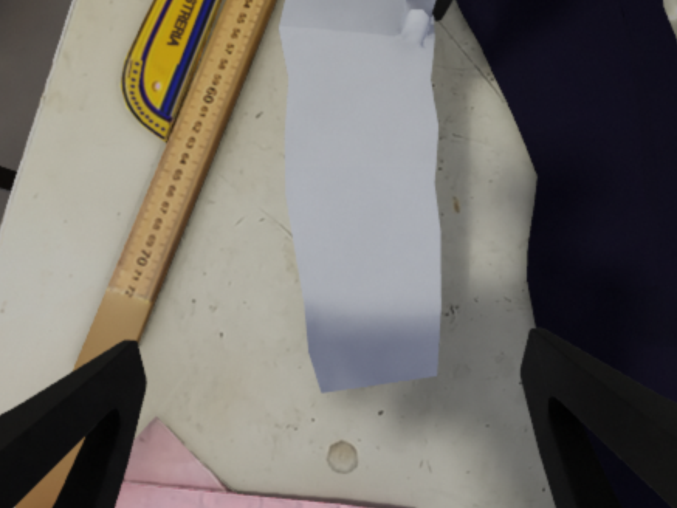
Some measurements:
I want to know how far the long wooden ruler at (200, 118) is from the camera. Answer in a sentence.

That's 29.3 cm.

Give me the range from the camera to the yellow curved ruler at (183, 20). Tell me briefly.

Estimated at 29.9 cm.

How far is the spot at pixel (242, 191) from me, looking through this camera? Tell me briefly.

Around 29.6 cm.

